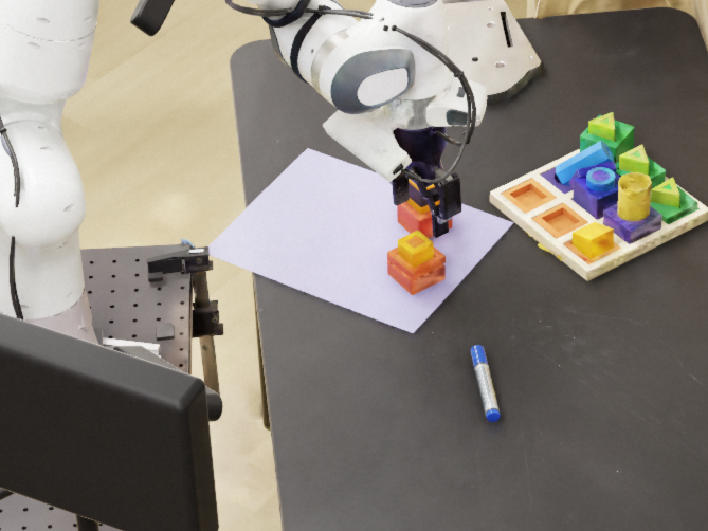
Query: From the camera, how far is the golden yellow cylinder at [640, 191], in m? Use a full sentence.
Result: The golden yellow cylinder at [640, 191] is at a depth of 3.35 m.
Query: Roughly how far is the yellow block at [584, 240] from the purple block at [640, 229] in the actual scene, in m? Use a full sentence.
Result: A string stretched from the yellow block at [584, 240] to the purple block at [640, 229] would measure 0.08 m.
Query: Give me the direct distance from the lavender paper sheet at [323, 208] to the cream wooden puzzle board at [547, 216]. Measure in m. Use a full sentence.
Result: A straight line from the lavender paper sheet at [323, 208] to the cream wooden puzzle board at [547, 216] would be 0.30 m long.
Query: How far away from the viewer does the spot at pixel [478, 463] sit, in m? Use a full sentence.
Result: In this image, the depth of the spot at pixel [478, 463] is roughly 3.10 m.
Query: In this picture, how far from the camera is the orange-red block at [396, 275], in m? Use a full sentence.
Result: The depth of the orange-red block at [396, 275] is 3.35 m.
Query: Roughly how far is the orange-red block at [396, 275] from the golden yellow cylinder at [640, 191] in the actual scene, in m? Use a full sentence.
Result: A string stretched from the orange-red block at [396, 275] to the golden yellow cylinder at [640, 191] would measure 0.34 m.
